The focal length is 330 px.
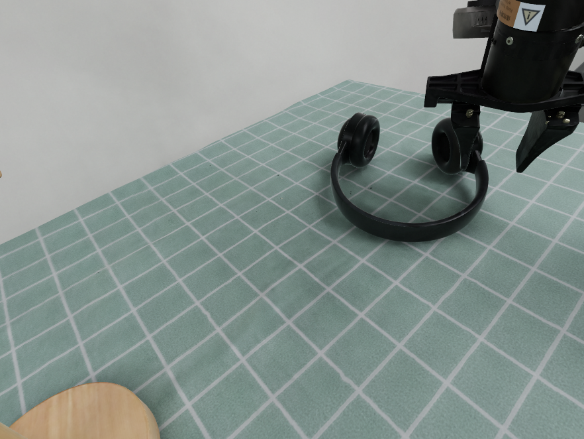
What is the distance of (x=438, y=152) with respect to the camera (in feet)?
1.370

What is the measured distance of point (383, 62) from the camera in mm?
792

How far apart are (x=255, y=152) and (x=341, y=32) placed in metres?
0.340

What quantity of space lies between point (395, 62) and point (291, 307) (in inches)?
29.74

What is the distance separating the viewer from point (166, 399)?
0.250 metres

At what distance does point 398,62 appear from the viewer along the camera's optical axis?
0.832 meters

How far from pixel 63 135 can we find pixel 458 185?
19.30 inches

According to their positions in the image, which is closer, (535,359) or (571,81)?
(535,359)

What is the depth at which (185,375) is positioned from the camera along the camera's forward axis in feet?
0.861

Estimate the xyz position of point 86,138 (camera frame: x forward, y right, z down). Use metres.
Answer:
(0.447, -0.265, -0.105)

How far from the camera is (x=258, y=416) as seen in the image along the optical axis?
0.232 meters

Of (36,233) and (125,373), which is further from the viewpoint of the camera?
(36,233)

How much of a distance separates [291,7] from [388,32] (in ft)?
0.997

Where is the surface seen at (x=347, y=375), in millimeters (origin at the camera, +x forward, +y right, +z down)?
(244, 41, 114)

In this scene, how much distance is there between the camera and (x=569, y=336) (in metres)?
0.238

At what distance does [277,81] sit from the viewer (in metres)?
0.610

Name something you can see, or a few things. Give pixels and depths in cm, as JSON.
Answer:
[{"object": "black headphones", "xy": [362, 140], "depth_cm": 40.5}]

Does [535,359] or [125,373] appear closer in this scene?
[535,359]
